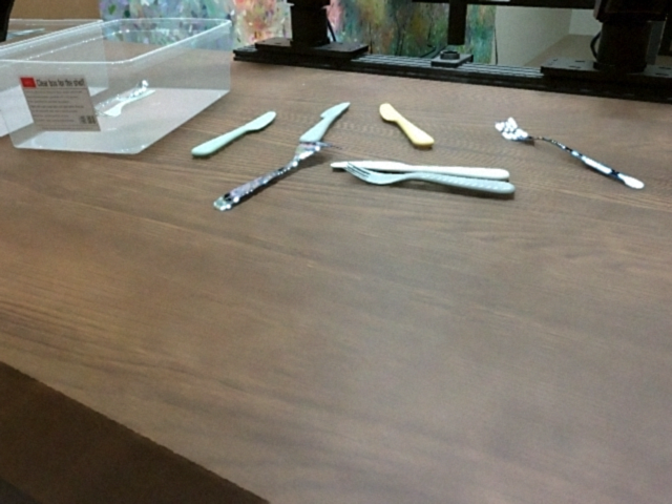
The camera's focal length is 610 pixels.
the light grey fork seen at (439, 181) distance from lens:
0.557 m.
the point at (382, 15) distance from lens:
2.484 m.
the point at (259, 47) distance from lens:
1.078 m.
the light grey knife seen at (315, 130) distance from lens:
0.701 m.
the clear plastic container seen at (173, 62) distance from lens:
0.709 m.
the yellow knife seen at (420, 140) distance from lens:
0.663 m.
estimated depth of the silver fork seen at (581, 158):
0.608 m.
